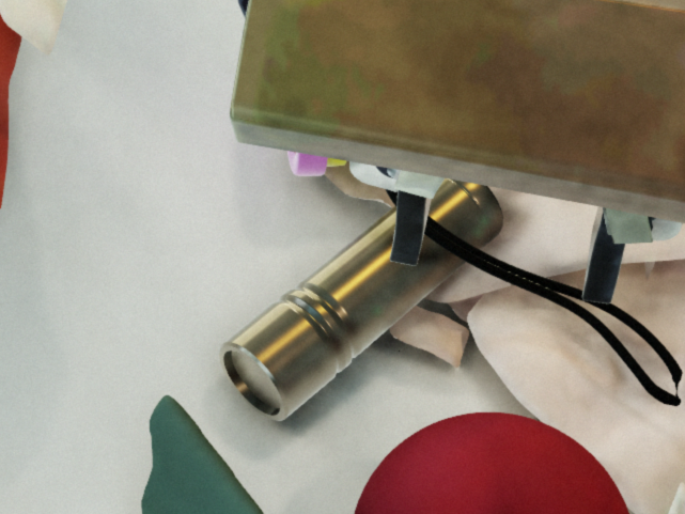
The depth of the spot at pixel <51, 452> is 102.9 centimeters.
The spot at pixel <297, 47> has a depth from the camera of 71.9 centimeters.
The depth at the spot at pixel <613, 451> is 104.6 centimeters.
